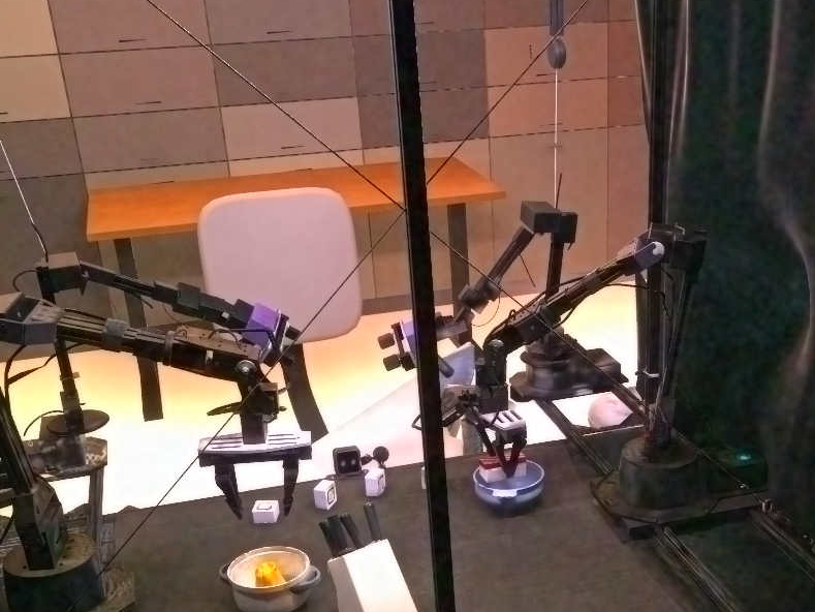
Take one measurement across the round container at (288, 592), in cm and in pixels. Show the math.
Real size ≈ 12.0 cm
Edges: (235, 600), (308, 559)
Size in pixels = √((308 − 235)² + (600 − 559)²) = 84 px
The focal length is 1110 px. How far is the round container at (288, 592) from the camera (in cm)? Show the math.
Distance from the camera = focal length × real size / size in pixels = 1110 × 12.0 / 84 = 158.6 cm
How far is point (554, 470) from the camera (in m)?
2.006
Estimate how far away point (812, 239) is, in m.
1.541
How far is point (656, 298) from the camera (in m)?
2.065
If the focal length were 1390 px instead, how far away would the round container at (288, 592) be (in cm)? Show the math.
Distance from the camera = focal length × real size / size in pixels = 1390 × 12.0 / 84 = 198.6 cm
